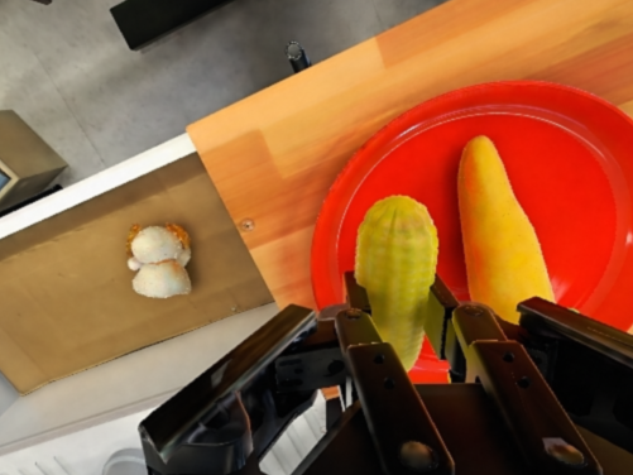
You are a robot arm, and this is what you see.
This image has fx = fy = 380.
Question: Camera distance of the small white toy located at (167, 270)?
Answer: ~29.7 centimetres

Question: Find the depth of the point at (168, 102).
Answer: ~73.0 centimetres

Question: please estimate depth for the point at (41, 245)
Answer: ~32.3 centimetres

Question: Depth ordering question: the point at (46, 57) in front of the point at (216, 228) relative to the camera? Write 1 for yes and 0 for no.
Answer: 0

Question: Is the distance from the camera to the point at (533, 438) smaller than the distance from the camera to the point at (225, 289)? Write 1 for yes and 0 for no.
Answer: 1

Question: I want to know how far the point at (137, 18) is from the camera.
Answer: ~64.6 centimetres

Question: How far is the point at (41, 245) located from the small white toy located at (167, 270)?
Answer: ~12.5 centimetres

